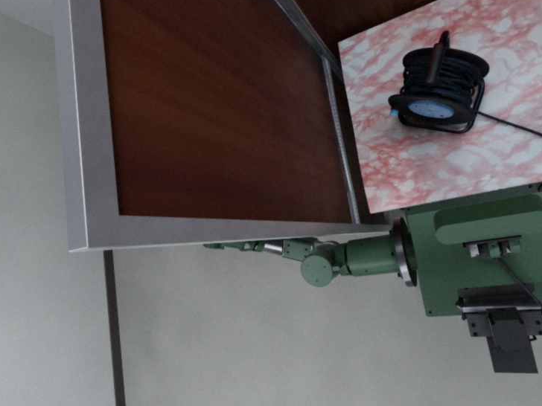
- Between the spot at pixel (187,163) and the black cable reel located at (424,102), how much farther out is the latter? Use a full sentence.
- Seen from the camera, the black cable reel located at (424,102) lies further off than the spot at pixel (187,163) by about 427 millimeters.
- How far is the spot at pixel (334,359) from where the picture was taken? Use a full sentence.
- The spot at pixel (334,359) sits 1996 millimeters from the camera.
- Which one is farther, camera-wise: the spot at pixel (382,314) or the spot at pixel (232,158)? Use a full sentence.
- Comparing the spot at pixel (232,158) and the spot at pixel (382,314), the more distant object is the spot at pixel (382,314).
- What's the camera's distance to the spot at pixel (126,54)? Use a full sentence.
- The distance from the camera to the spot at pixel (126,54) is 467 millimeters.
- Do you think the spot at pixel (432,337) or the spot at pixel (140,103) is closer to the camera? Use a full sentence.
- Of the spot at pixel (432,337) and the spot at pixel (140,103), nearest the camera position is the spot at pixel (140,103).
